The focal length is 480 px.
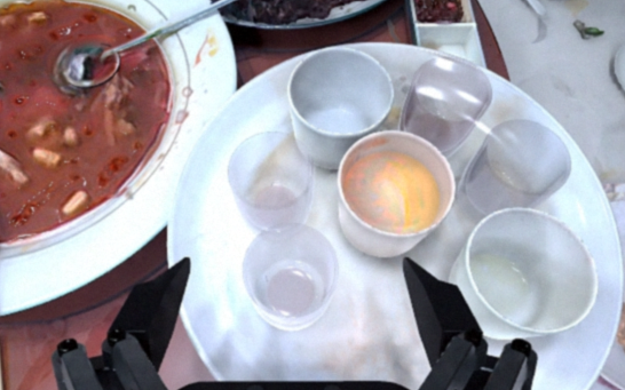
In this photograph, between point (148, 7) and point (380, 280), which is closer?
point (380, 280)

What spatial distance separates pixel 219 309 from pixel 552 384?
212 mm

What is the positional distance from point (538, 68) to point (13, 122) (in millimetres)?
575

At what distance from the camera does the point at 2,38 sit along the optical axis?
45.3 centimetres

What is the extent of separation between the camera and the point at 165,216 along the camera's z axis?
35.6 cm

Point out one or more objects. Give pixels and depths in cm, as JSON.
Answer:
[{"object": "small glass", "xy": [538, 154], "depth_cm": 33.3}, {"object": "cup", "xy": [387, 215], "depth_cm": 30.9}]

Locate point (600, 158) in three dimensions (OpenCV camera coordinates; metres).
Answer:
(0.317, -0.041, 0.533)

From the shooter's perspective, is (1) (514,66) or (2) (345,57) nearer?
(2) (345,57)

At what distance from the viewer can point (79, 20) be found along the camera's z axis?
1.519 ft

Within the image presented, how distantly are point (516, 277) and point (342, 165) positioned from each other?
0.484 ft

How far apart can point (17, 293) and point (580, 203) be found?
1.328 ft

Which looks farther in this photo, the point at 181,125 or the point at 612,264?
the point at 181,125

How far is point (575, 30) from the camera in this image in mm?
607

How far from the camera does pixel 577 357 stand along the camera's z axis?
0.306 metres

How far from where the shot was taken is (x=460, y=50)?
52.2 centimetres

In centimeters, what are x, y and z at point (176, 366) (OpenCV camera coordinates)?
(-11.0, 13.9, 39.4)

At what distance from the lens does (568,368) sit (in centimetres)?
30.4

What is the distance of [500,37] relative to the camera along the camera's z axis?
1.969 ft
